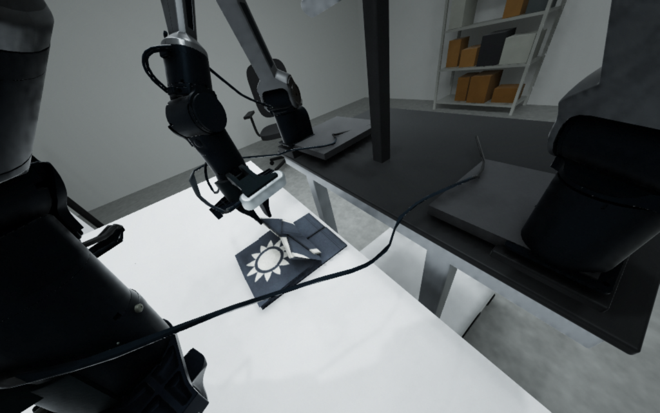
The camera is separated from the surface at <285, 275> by 15.7 in.
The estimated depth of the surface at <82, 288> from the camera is 4.2 in.
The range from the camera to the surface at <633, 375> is 27.6 in.
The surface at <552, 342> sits 31.8 in from the camera.
